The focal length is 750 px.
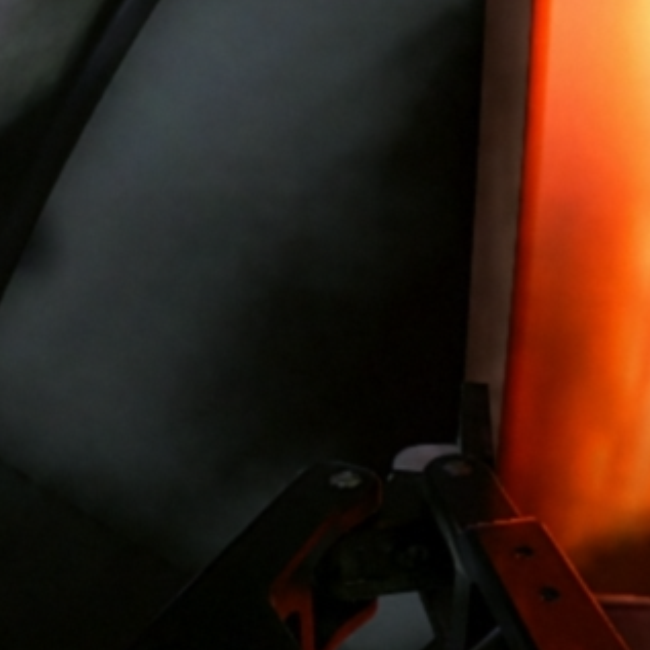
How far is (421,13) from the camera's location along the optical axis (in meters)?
0.306

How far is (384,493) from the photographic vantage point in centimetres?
12.5

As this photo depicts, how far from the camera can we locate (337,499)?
0.114 meters

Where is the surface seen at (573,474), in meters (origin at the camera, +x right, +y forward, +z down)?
(0.042, 0.122, 0.025)

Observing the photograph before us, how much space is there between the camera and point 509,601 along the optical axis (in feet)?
0.276

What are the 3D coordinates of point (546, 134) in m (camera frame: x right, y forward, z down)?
(0.031, 0.104, -0.028)

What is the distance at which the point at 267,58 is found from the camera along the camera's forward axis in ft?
1.052

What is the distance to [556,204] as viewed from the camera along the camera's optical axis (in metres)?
0.107

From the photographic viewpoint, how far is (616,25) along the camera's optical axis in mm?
96

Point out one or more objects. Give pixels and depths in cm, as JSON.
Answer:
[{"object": "orange block", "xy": [607, 111], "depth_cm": 10.1}]

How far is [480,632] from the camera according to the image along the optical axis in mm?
100
